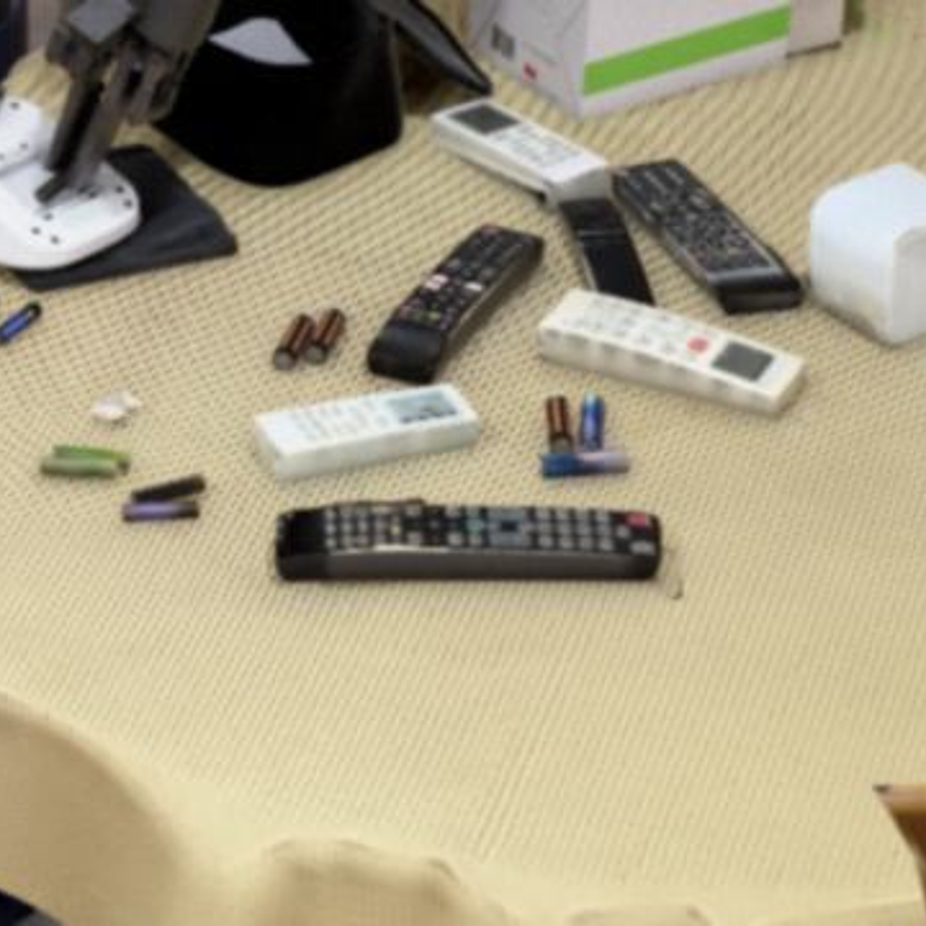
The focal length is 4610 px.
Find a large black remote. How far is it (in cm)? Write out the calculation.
Position in the image: (340, 556)
Opposite edges: (275, 540), (660, 537)
Size in the image = √((660 − 275)² + (540 − 537)²) = 385 px
Real size ≈ 21.0 cm
Depth = focal length × real size ÷ size in the image = 4610 × 21.0 ÷ 385 = 251.5 cm
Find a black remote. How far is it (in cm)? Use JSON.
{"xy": [729, 263], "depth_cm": 276.3}
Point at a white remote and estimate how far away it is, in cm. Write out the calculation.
Position in the image: (309, 430)
Opposite edges: (257, 451), (475, 412)
Size in the image = √((475 − 257)² + (451 − 412)²) = 221 px
Real size ≈ 12.7 cm
Depth = focal length × real size ÷ size in the image = 4610 × 12.7 ÷ 221 = 264.9 cm
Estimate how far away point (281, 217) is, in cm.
286.1
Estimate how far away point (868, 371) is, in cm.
269.9
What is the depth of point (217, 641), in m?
2.459
